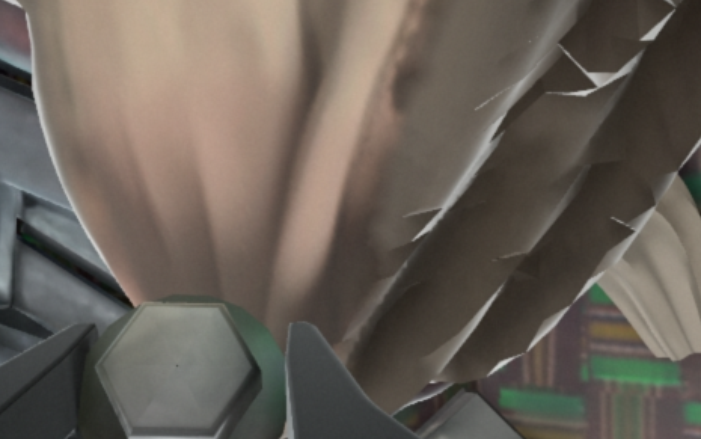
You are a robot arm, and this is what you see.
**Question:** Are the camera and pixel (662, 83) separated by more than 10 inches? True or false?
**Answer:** False

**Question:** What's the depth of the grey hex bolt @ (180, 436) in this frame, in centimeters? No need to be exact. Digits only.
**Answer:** 11

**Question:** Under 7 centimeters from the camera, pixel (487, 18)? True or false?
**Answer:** False

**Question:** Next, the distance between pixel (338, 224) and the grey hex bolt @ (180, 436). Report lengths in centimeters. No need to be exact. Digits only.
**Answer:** 5

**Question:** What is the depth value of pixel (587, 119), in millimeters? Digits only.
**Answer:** 172

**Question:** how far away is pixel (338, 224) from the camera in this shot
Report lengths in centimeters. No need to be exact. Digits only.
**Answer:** 16

